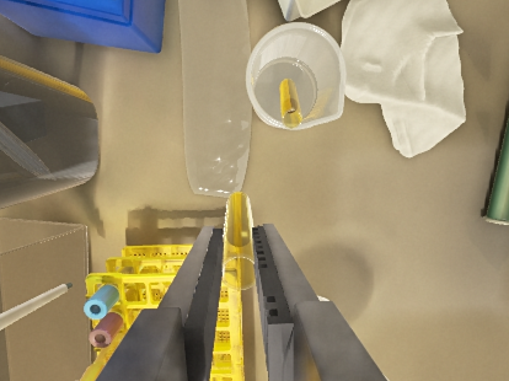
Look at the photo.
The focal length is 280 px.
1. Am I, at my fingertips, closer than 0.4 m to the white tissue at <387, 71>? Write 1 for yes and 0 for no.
1
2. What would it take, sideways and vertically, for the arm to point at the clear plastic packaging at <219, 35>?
Left: 0.015 m, up: 0.119 m
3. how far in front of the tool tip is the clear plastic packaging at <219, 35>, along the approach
0.157 m
